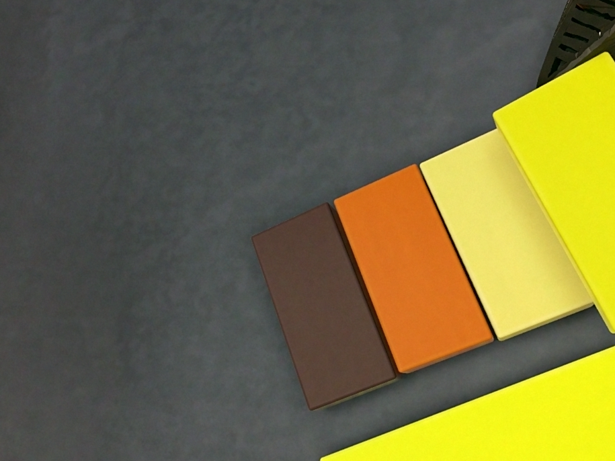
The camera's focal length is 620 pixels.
- depth reading for the orange block seen at (404, 279): 7 inches
- pixel (33, 327) observed depth: 9 inches
- pixel (581, 13) distance to camera: 6 inches
- pixel (367, 253) distance from viewpoint: 7 inches
- estimated depth of pixel (322, 108): 9 inches
- pixel (605, 396) distance to camera: 6 inches
- line length pixel (605, 396) to pixel (367, 253): 3 inches
